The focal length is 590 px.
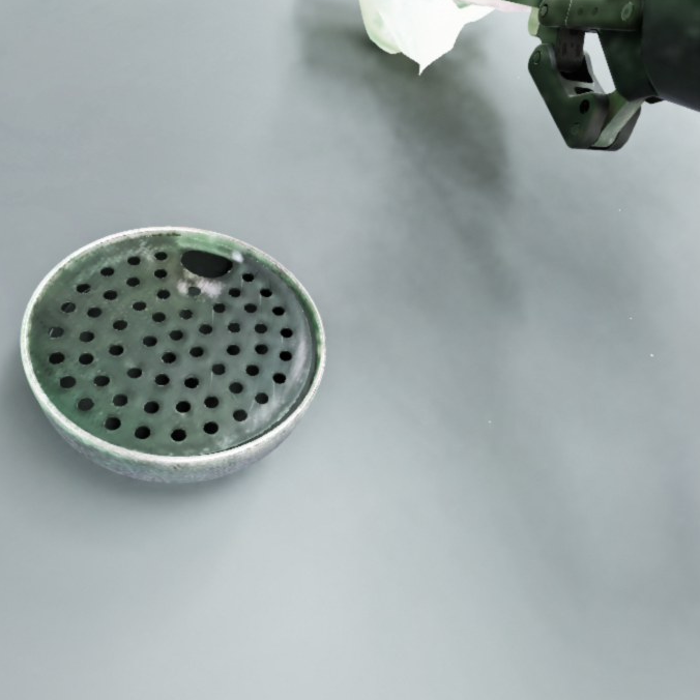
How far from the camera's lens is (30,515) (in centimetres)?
17.2

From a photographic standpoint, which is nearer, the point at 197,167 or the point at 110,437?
the point at 110,437

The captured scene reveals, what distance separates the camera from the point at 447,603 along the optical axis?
189 millimetres

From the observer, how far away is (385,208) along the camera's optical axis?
0.30 metres

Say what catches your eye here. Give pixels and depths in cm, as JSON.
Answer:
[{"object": "shallow round dish", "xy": [197, 463], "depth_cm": 15.7}, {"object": "round perforated disc", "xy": [293, 375], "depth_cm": 18.3}]

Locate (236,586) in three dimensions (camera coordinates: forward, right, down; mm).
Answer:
(175, -34, 71)

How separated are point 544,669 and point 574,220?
240mm

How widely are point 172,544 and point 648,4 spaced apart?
0.760 ft

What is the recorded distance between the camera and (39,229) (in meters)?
0.23

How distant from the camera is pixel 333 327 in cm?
24.4

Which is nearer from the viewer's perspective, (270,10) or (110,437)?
(110,437)

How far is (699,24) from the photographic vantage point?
182 millimetres

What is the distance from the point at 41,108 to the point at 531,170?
0.866 feet

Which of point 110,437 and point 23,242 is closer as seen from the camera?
point 110,437

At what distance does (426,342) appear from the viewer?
0.25 meters

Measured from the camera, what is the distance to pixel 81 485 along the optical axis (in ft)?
0.59

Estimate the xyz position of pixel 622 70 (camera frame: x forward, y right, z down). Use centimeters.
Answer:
(24.1, 11.0, -11.2)

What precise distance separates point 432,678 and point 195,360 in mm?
118
